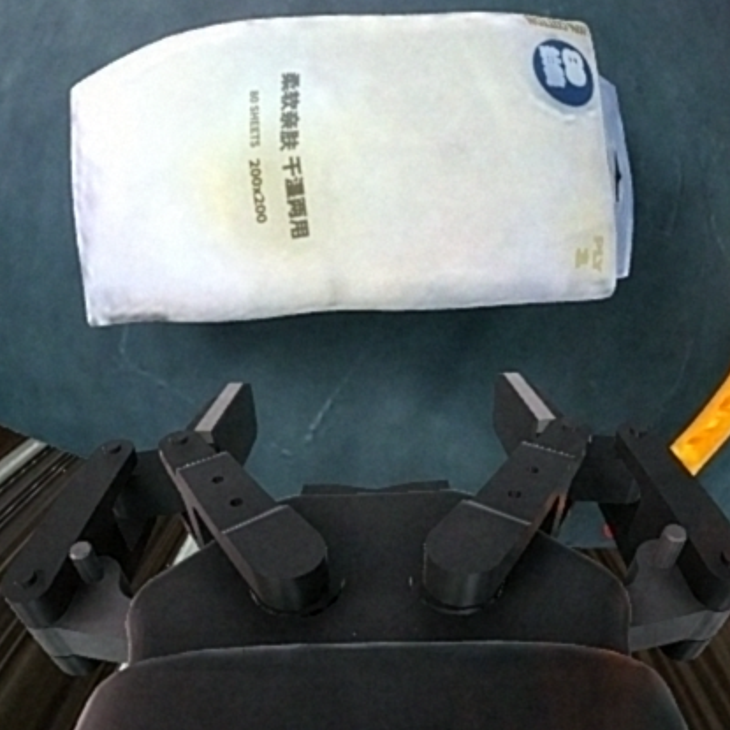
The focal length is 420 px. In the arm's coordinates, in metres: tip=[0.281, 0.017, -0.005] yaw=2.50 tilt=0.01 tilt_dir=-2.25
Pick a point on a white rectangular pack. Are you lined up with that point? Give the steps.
White rectangular pack: pixel (234, 220)
Spot straight below the gripper: (372, 335)
Error right in the image ≈ -0.046 m
Error up in the image ≈ 0.064 m
Image right, in the arm's axes = (cos(yaw), sin(yaw)) = (cos(2.50), sin(2.50)) = (-0.801, 0.598)
Image up, in the arm's axes = (-sin(yaw), cos(yaw)) = (-0.598, -0.801)
Move = error right · image right + error up · image up = -0.046 · (-0.801, 0.598) + 0.064 · (-0.598, -0.801) = (-0.001, -0.079) m
Goal = tip + move = (0.281, 0.017) + (-0.001, -0.079) = (0.280, -0.062) m
Distance to move = √((-0.001)² + (-0.079)²) = 0.079 m
Lined up (within 0.02 m)? 0.079 ≥ 0.02, so no
